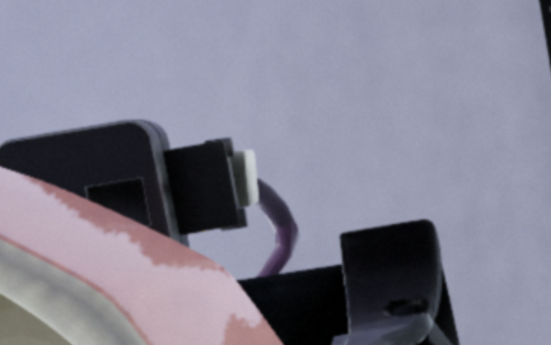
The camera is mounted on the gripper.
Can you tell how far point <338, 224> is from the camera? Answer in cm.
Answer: 66.8 cm
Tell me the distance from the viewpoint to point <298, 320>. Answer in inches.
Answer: 11.8 in
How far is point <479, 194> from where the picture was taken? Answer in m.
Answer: 0.663 m
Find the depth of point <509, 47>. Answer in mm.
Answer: 664 mm
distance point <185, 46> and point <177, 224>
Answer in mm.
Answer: 340 mm
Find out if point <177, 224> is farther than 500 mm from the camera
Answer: No
